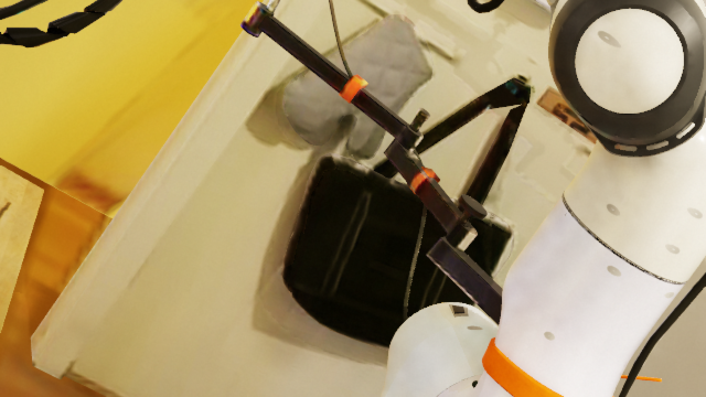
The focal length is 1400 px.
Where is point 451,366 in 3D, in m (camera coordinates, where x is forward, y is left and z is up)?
(1.076, -0.076, -0.130)

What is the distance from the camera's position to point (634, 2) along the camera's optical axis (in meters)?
0.878

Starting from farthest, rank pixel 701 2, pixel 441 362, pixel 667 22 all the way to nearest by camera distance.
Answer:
pixel 441 362 > pixel 701 2 > pixel 667 22

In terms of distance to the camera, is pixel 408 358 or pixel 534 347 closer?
pixel 534 347

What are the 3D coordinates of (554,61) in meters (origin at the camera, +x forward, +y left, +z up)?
(0.910, -0.131, 0.089)

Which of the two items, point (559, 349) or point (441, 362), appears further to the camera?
point (441, 362)

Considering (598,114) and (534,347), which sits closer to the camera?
(598,114)

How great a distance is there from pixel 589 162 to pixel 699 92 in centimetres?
12.3

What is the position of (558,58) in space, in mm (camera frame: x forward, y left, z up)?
(904, -133, 90)

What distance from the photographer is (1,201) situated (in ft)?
5.167

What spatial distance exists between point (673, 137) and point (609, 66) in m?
0.079

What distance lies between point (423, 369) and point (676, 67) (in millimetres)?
336

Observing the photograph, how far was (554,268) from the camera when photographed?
0.998 m

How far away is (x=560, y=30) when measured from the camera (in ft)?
2.960

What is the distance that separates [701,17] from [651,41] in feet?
0.149

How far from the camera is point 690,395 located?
2.677 metres

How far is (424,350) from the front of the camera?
1105 millimetres

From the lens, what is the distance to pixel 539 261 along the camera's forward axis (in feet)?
3.311

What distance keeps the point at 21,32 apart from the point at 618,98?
15.60 inches

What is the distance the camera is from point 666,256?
97.3 cm

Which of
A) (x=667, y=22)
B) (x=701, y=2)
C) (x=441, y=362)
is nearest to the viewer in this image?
(x=667, y=22)

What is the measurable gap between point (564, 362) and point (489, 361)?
5.4 centimetres

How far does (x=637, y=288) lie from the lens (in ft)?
3.221
